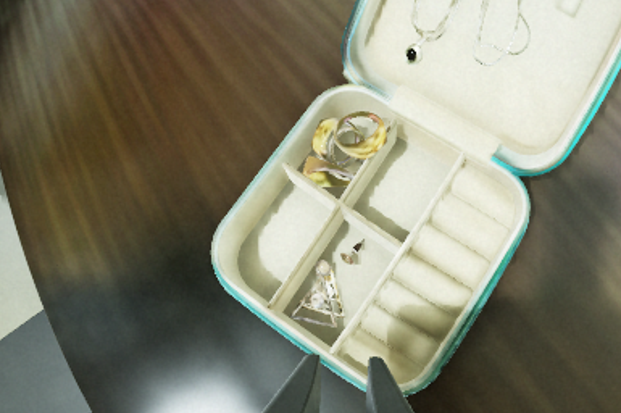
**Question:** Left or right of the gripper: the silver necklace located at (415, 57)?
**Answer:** Right, I think.

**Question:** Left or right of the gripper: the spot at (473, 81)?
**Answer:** Right, I think.

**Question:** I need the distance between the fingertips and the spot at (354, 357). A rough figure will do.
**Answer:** Approximately 0.05 m.

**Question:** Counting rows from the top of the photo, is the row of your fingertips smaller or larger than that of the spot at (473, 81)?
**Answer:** The row number is larger for the fingertips.

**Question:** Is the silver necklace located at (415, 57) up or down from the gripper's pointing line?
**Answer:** The gripper should go up.

